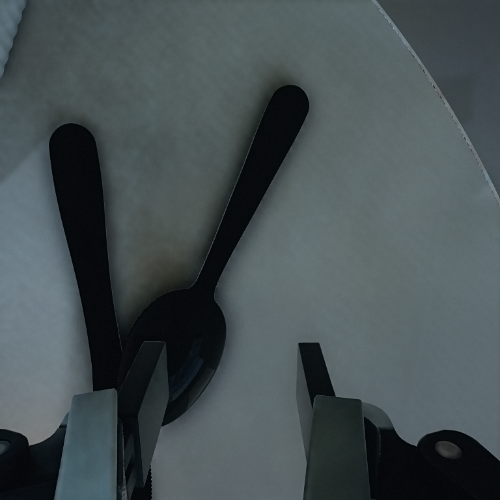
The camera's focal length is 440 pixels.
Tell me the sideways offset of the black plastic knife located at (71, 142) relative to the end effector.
Left: 3 inches.
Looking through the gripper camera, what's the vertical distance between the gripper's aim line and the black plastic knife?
Up: 3 inches.
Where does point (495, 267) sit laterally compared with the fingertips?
Right: 5 inches.
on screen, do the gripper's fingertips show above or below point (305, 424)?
The gripper's fingertips appear above point (305, 424) in the image.
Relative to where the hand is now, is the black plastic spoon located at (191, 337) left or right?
Left.
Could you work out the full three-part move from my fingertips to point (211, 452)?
Left: 0 inches / down: 2 inches / forward: 1 inch.
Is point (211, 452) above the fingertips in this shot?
No.
